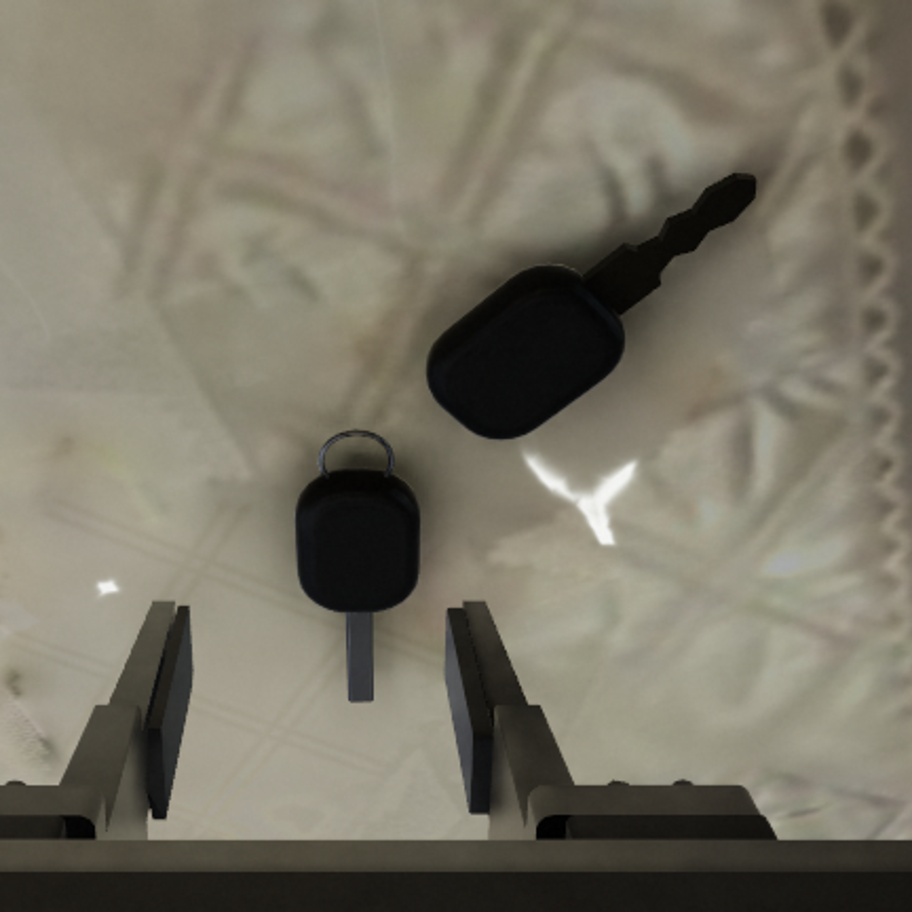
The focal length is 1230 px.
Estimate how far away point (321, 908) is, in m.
0.124
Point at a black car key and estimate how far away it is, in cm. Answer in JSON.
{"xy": [526, 381], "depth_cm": 22.7}
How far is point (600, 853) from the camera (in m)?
0.132
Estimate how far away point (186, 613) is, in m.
0.216
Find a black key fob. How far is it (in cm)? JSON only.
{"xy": [370, 511], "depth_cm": 24.6}
